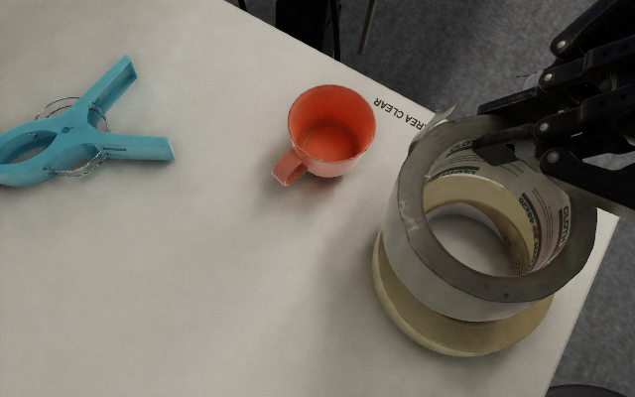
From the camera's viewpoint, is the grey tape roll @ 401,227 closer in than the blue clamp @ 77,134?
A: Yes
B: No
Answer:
A
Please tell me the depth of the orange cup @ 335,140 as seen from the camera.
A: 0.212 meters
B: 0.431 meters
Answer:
B
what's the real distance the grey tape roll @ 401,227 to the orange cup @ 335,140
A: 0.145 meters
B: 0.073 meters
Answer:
A
